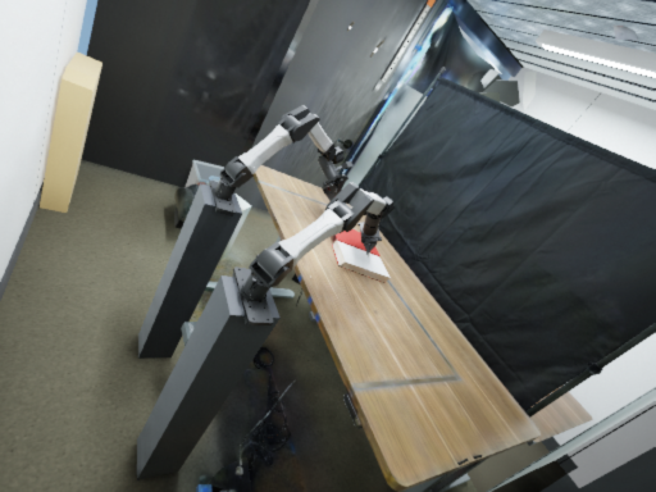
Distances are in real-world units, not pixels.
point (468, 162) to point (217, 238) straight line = 4.0 feet
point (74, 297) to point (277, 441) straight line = 3.8 feet
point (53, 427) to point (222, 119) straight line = 7.1 feet
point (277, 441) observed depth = 5.1 feet
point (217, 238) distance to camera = 4.1 feet
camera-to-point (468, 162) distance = 5.4 feet
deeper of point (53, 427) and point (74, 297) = Point (74, 297)
